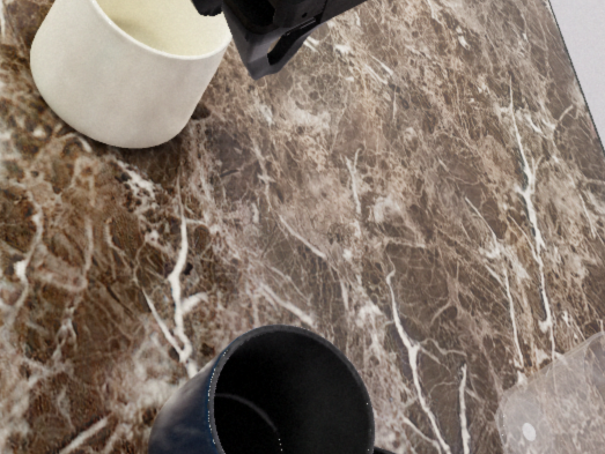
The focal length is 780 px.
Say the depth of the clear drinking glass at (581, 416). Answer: 0.464 m
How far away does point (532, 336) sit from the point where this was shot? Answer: 0.603 m
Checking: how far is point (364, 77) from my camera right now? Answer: 0.647 m
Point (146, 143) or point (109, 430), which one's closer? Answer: point (109, 430)
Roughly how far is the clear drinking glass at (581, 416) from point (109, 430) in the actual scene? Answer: 0.276 m
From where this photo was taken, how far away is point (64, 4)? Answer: 0.436 m
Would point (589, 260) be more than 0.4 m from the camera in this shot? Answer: yes
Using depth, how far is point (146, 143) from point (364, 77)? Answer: 0.230 m
